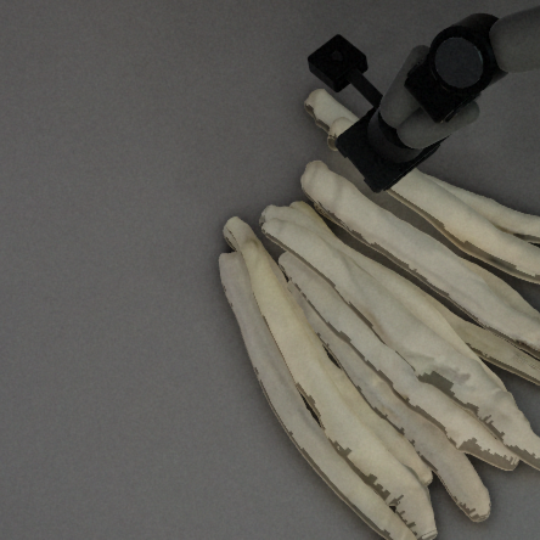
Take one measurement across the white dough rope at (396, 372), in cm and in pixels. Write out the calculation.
Actual span ~ 29.2 cm
Edge pixels: (278, 264), (502, 469)
Span in the image = sqrt((502 - 278)**2 + (469 - 264)**2) = 304 px
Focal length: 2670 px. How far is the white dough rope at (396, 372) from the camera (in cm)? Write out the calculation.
Distance = focal length * actual span / span in the image = 2670 * 29.2 / 304 = 256.5 cm
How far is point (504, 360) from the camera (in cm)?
252.3
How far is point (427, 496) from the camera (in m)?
2.463
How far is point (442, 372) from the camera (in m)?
2.484
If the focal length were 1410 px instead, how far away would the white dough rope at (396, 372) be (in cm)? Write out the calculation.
Distance = focal length * actual span / span in the image = 1410 * 29.2 / 304 = 135.4 cm
